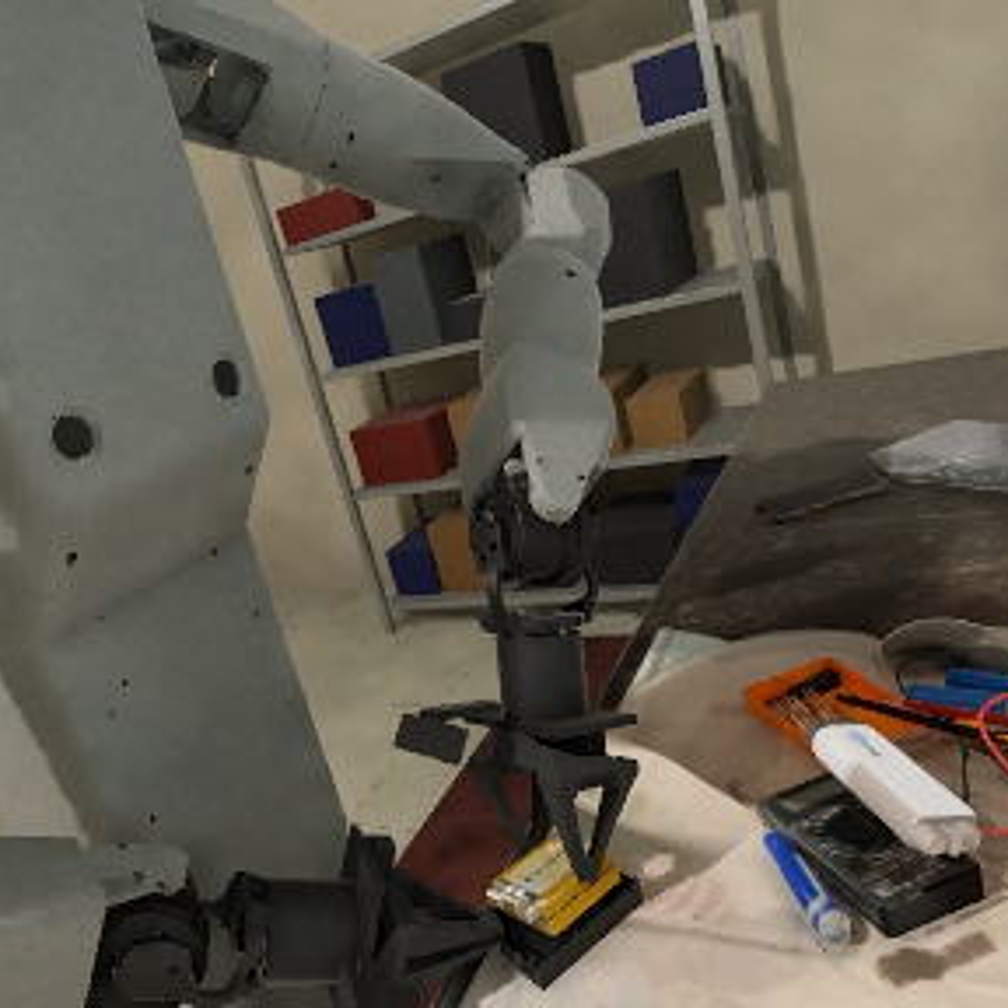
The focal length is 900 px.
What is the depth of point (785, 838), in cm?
58.3
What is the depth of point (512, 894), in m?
0.57
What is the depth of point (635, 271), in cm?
226.1
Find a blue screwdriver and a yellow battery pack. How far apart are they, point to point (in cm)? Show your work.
Blue screwdriver: pixel (831, 915), depth ≈ 50.9 cm
Yellow battery pack: pixel (526, 883), depth ≈ 57.5 cm
Gap across the image ≈ 16.2 cm
Depth gap = 57.5 - 50.9 = 6.6 cm
Straight-line distance = √(gap across the image² + depth gap²) = √(16.2² + 6.6²) = 17.5 cm
